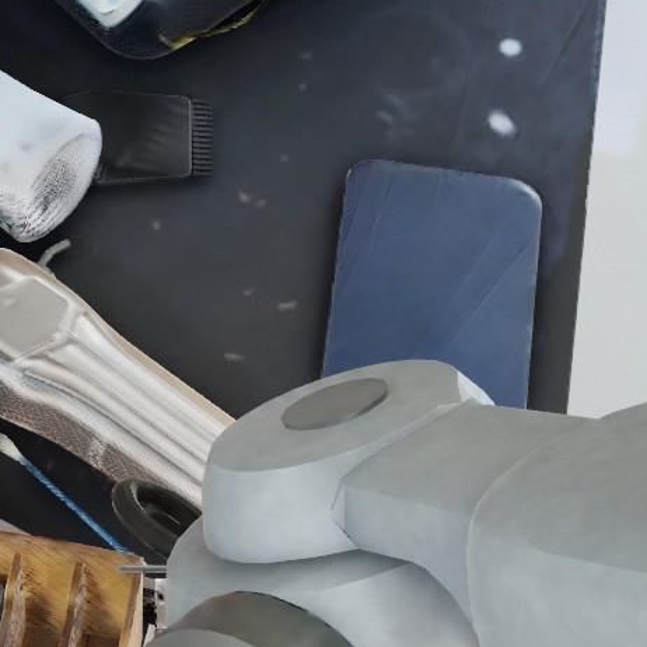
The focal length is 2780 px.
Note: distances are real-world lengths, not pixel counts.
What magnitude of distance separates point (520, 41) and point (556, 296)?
0.131 meters

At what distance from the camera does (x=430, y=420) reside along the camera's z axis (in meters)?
0.529

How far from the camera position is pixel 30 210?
1.049 metres

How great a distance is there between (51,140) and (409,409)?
0.523 m

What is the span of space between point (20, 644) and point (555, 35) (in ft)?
1.185

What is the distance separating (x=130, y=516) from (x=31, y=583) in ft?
1.064

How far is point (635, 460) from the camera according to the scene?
1.522ft

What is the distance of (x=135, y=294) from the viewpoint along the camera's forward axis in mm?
1066

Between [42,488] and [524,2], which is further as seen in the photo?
[524,2]

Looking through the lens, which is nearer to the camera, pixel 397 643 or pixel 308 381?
pixel 397 643

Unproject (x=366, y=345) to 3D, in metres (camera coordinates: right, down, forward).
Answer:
(0.016, 0.008, 1.047)

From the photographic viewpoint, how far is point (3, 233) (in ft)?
3.541

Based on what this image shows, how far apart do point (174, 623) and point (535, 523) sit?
0.319ft

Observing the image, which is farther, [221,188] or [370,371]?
[221,188]

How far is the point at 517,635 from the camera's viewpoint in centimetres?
45.4

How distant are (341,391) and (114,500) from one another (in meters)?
0.108

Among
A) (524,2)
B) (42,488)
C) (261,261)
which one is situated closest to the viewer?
(42,488)

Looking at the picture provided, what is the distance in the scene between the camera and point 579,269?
3.564 feet

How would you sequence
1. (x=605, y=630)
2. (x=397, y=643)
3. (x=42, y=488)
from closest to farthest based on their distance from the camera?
(x=605, y=630) → (x=397, y=643) → (x=42, y=488)

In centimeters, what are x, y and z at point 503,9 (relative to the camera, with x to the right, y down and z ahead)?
(7.5, -13.2, 116.3)

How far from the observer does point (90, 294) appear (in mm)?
1065

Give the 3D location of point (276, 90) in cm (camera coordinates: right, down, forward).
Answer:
(-1.9, -9.5, 113.0)

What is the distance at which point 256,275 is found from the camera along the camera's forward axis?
1075 millimetres
